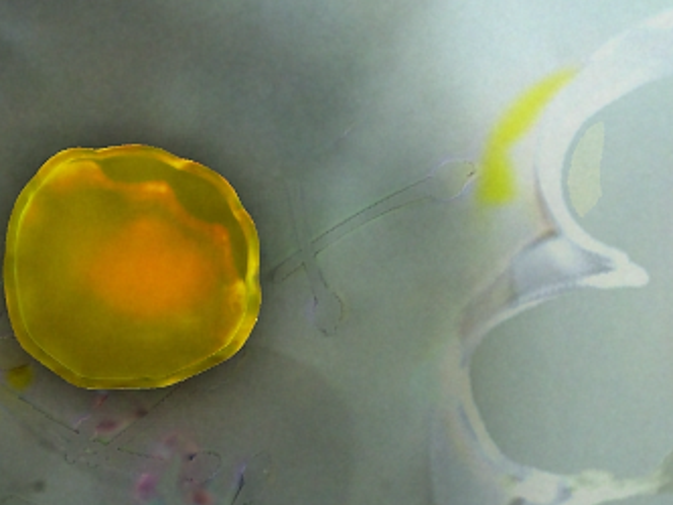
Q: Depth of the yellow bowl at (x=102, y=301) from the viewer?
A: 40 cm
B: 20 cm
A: A
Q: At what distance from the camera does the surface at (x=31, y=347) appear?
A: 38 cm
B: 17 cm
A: A
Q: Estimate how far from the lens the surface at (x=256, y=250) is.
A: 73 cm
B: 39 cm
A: B
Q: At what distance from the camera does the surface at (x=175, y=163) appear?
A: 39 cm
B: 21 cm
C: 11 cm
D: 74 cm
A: A
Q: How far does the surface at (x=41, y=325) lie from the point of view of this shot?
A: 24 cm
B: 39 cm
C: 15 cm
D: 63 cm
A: B
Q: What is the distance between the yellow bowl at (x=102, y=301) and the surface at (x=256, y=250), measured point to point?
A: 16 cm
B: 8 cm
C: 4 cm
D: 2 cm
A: C
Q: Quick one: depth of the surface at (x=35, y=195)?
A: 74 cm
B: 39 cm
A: B
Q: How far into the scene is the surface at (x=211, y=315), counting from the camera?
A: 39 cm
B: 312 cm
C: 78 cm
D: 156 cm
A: A
